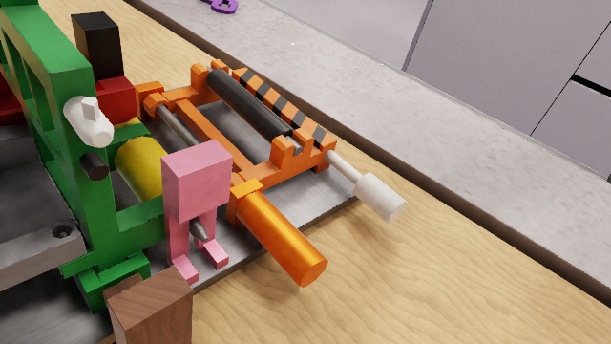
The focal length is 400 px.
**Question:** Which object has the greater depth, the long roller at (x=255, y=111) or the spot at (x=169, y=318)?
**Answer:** The long roller at (x=255, y=111)

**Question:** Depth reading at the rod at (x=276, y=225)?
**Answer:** 178 millimetres

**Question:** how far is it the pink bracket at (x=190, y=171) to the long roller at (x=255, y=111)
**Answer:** 93 millimetres

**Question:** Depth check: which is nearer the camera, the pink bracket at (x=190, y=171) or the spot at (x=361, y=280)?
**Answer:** The pink bracket at (x=190, y=171)

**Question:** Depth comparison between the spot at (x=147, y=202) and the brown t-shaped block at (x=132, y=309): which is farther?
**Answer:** The spot at (x=147, y=202)

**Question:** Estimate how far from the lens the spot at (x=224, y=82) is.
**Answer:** 236 millimetres

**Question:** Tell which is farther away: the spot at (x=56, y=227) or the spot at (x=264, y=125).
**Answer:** The spot at (x=264, y=125)

